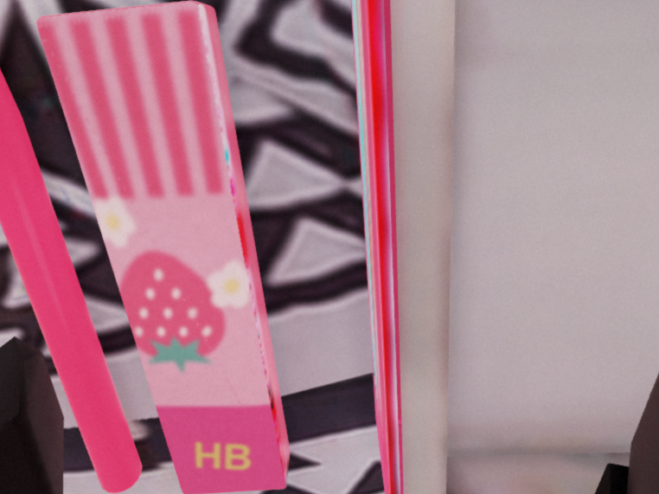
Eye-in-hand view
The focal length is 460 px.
Which is farther out, pixel 113,257 or the pink stick at 92,400?
=> The pink stick at 92,400
Compute the depth of pixel 569,355 in camera coordinates. [centimetres]
=> 12.9 centimeters
What's the depth to the pink pencil case at 194,285, in centimetres?
=> 14.5 centimeters
